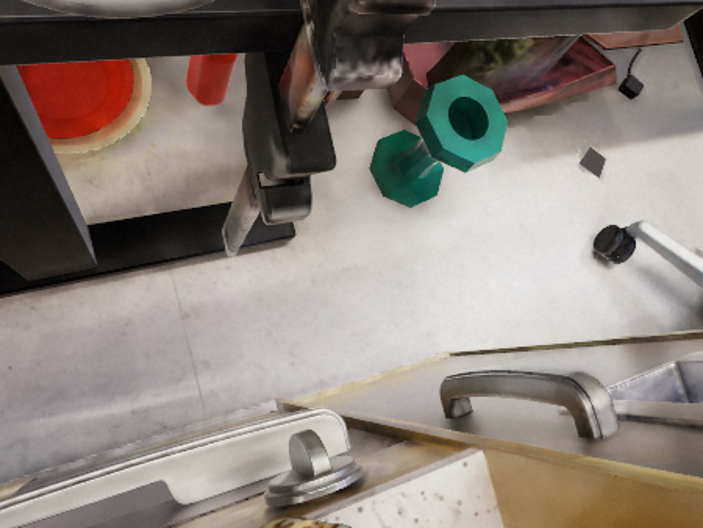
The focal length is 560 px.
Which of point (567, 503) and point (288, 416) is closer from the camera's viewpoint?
point (567, 503)

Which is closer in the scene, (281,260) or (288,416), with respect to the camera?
(288,416)

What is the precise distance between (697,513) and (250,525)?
20.7 centimetres

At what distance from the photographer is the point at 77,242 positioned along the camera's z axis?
0.603m

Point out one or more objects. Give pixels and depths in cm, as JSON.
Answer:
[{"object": "green stand", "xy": [475, 122], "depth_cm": 80.4}, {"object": "grey cable", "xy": [163, 3], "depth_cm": 10.6}, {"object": "red plate", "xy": [121, 124], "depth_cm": 77.7}, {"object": "oven knob", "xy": [310, 453], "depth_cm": 29.9}]

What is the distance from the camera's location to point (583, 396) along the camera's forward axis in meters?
0.277

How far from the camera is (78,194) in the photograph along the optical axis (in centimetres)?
79.1

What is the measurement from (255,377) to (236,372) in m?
0.027

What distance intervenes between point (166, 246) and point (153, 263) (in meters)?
0.028

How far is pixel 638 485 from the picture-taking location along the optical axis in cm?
19.5

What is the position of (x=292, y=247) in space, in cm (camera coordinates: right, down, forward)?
(-8.9, -2.5, 87.3)

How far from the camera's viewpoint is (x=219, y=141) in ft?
2.843

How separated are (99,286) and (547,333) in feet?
2.402

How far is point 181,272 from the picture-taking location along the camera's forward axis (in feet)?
2.671

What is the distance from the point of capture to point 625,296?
42.11 inches

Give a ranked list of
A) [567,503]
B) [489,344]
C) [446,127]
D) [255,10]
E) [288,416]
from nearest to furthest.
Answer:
[255,10]
[567,503]
[288,416]
[446,127]
[489,344]

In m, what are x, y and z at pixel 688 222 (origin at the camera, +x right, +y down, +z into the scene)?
(0.727, -0.090, 1.163)

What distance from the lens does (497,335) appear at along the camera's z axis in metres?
0.961
